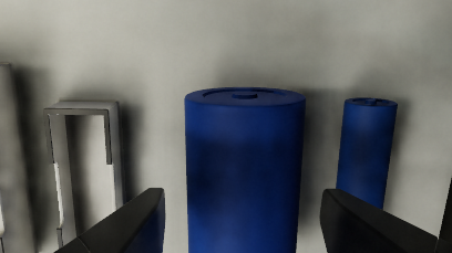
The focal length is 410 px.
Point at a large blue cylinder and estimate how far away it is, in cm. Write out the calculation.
Position in the image: (262, 210)
Opposite edges: (187, 198), (300, 198)
Size in pixels = 300 − 187 = 113 px
Real size ≈ 3.1 cm
Distance from the camera = focal length × real size ÷ size in pixels = 410 × 3.1 ÷ 113 = 11.2 cm
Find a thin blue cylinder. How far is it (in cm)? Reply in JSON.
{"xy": [368, 148], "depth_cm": 11.8}
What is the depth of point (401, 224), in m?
0.084
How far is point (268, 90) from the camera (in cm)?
11.9
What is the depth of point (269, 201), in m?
0.104
